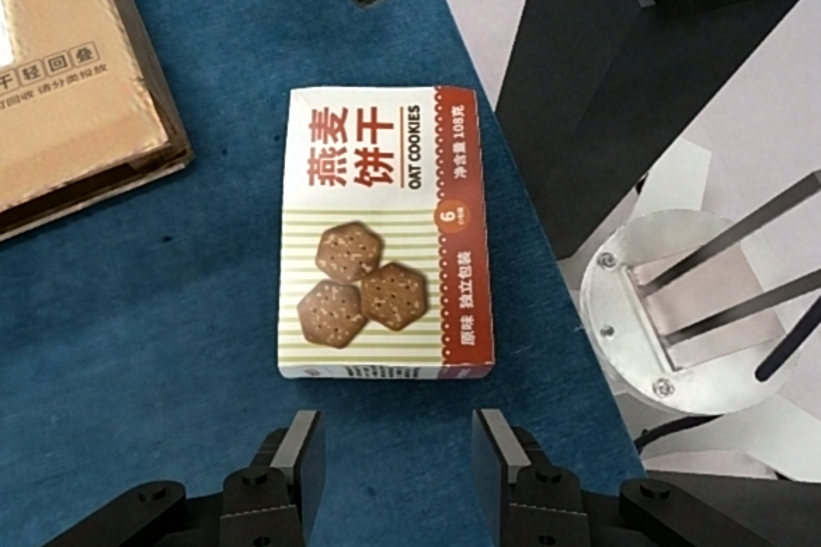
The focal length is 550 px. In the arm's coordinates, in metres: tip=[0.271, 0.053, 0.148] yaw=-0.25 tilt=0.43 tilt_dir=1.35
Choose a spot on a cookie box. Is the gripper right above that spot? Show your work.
Cookie box: at (388, 188)
Where the gripper would land: (399, 450)
Offset right in the picture ≈ -0.004 m
Offset up in the picture ≈ 0.128 m
Picture right, in the arm's axes = (cos(yaw), sin(yaw)) = (cos(-0.25), sin(-0.25)) = (0.969, -0.247)
Picture up, in the arm's axes = (-sin(yaw), cos(yaw)) = (0.247, 0.969)
Move = offset right · picture right + offset up · picture up = -0.004 · (0.969, -0.247) + 0.128 · (0.247, 0.969) = (0.028, 0.125) m
Target = tip + move = (0.271, 0.053) + (0.028, 0.125) = (0.299, 0.178) m
Length of the move = √(0.028² + 0.125²) = 0.128 m
Lined up (within 0.02 m)? 0.128 ≥ 0.02, so no
